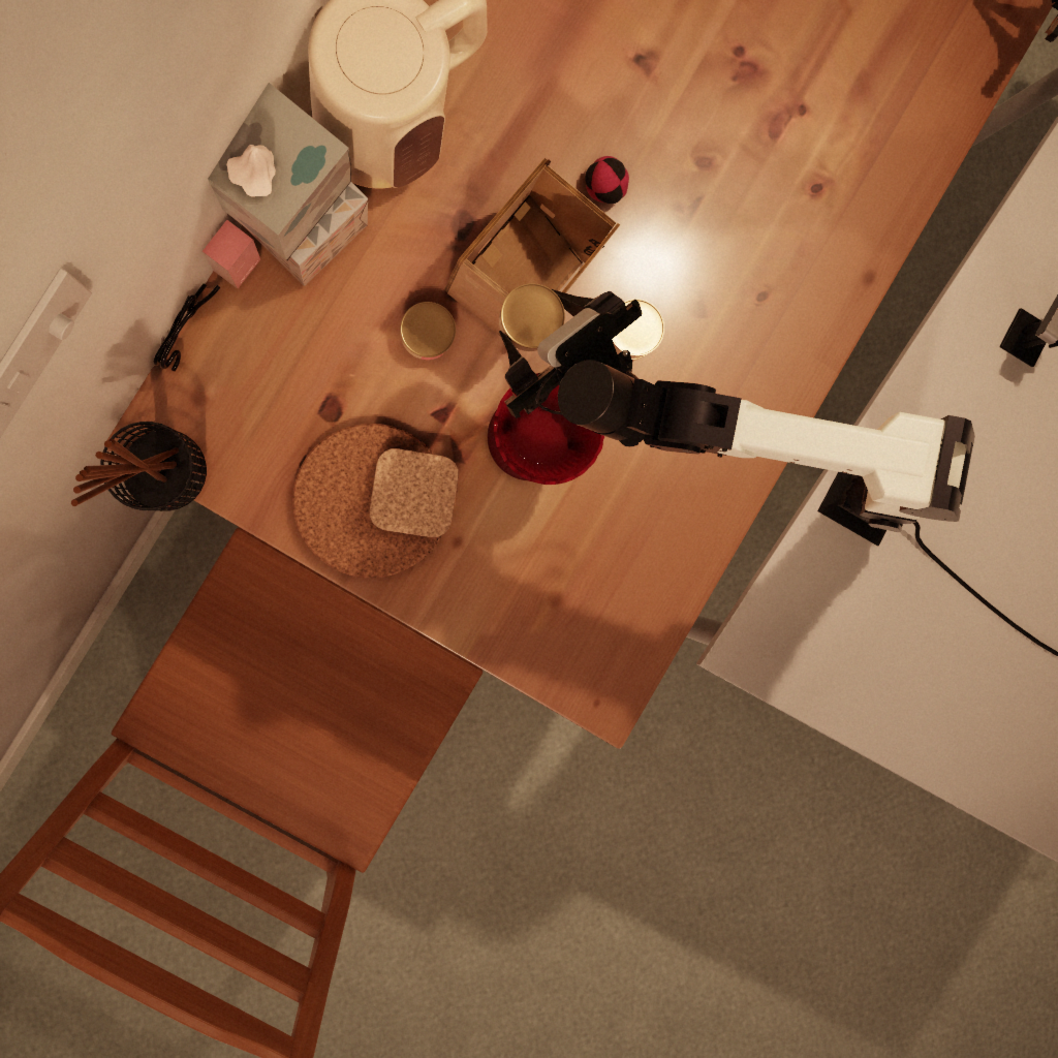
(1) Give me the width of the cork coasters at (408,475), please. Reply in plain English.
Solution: The width of the cork coasters at (408,475) is 10 centimeters.
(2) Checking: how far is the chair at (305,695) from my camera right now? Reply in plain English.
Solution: The chair at (305,695) is at a depth of 174 centimeters.
